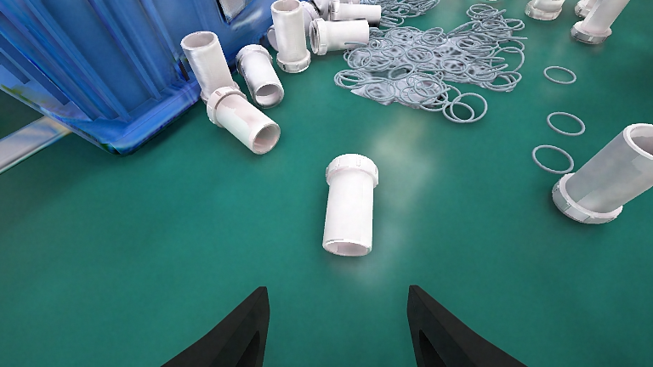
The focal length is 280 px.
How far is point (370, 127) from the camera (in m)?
0.21
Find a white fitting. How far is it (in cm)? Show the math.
Pixel: (353, 195)
Endpoints: (348, 256), (353, 153)
Size in the image = sqrt((353 - 348)^2 + (256 - 153)^2) = 103 px
True size ≈ 5.5 cm
Depth = focal length * true size / size in the image = 280 * 5.5 / 103 = 15.0 cm
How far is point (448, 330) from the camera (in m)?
0.07
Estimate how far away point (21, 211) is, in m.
0.17
